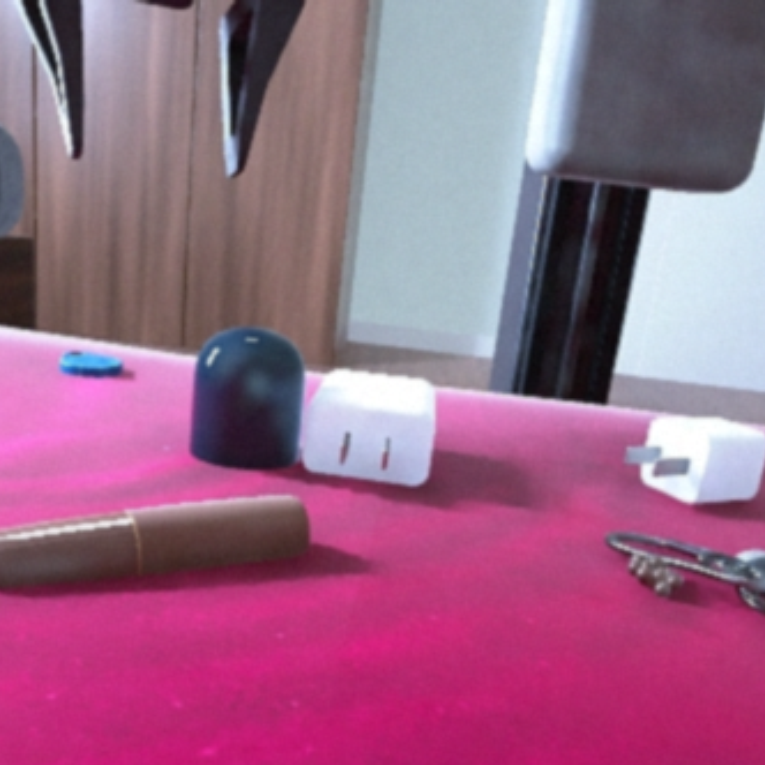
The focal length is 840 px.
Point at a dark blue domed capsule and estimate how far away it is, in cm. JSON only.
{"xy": [229, 381], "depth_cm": 25.6}
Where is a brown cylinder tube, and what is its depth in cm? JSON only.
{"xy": [194, 531], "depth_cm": 18.3}
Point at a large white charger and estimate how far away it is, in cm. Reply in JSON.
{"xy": [360, 445], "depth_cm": 26.5}
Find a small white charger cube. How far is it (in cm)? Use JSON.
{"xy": [683, 468], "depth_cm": 28.1}
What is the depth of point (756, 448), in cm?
28.4
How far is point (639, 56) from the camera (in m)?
0.624
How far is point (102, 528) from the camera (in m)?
0.175
